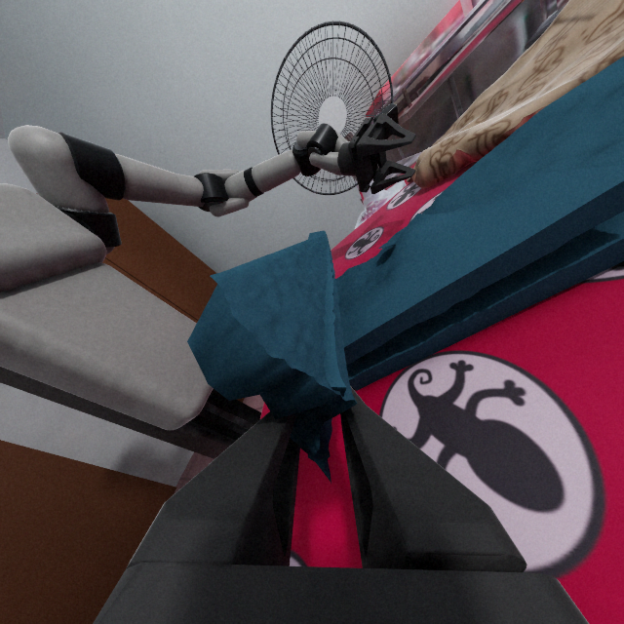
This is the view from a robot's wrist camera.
Prompt: Depth estimate for the point at (317, 542), please.
Response: 5.6 in.

Prompt: Depth estimate for the teal garment at (468, 249), please.
Response: 5.6 in.

Prompt: Depth estimate for the standing fan at (309, 95), please.
Response: 23.8 in.

